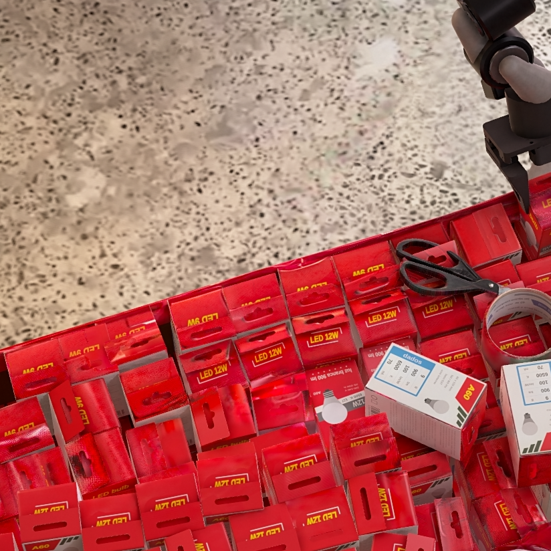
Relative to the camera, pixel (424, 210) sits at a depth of 3.65m.
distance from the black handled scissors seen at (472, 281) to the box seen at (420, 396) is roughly 0.17m
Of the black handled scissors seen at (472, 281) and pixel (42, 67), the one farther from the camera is pixel (42, 67).
